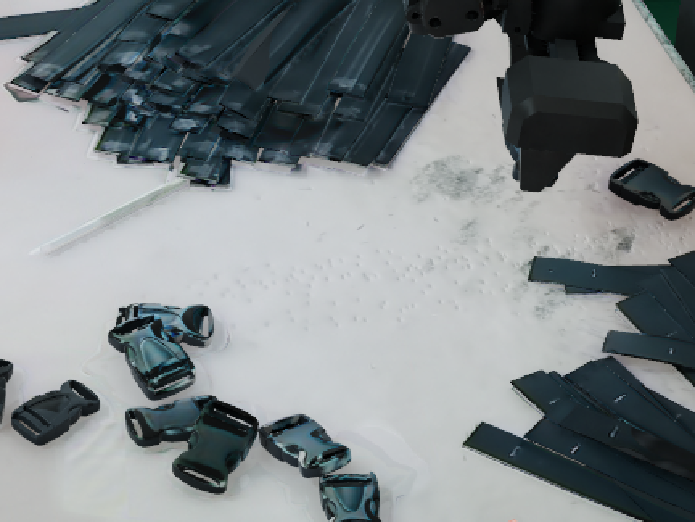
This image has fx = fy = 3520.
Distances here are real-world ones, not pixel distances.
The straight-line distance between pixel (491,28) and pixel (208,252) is 26 centimeters.
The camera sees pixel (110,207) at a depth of 182 centimeters.
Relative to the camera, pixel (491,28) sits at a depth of 197 centimeters.
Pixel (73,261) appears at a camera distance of 178 centimeters.
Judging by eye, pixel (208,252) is 180 centimeters from the camera.
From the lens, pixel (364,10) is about 196 centimeters away.
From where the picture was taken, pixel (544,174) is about 176 centimeters away.
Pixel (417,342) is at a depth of 175 centimeters.
